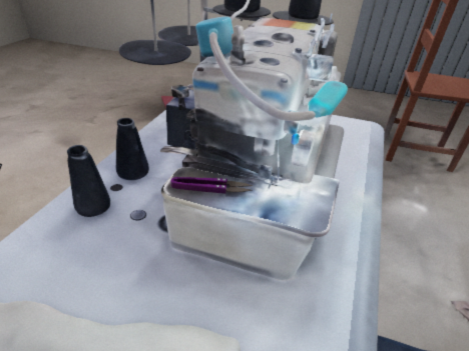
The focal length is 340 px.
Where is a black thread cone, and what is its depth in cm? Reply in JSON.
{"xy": [129, 167], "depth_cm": 61.1}
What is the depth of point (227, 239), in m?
0.434
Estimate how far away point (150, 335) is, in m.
0.369
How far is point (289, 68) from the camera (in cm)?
36.7
